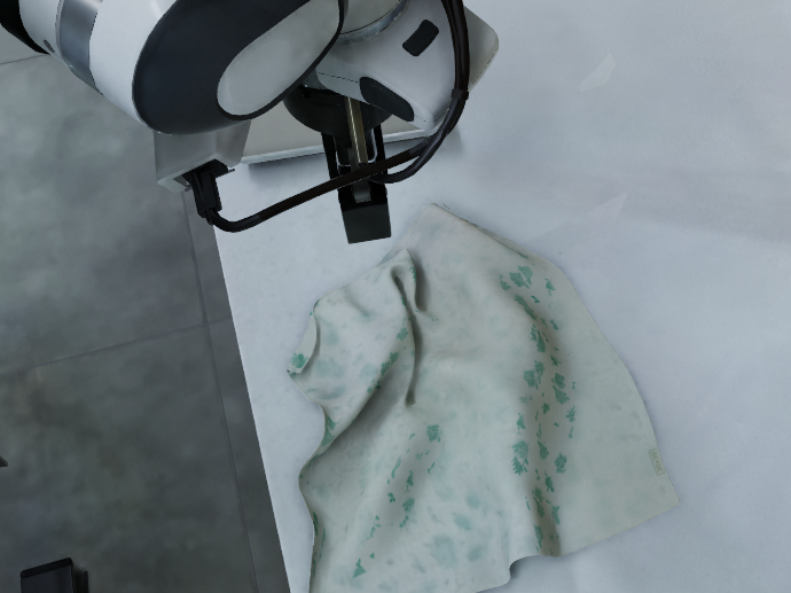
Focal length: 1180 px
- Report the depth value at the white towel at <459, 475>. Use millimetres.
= 856
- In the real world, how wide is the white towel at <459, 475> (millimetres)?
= 255
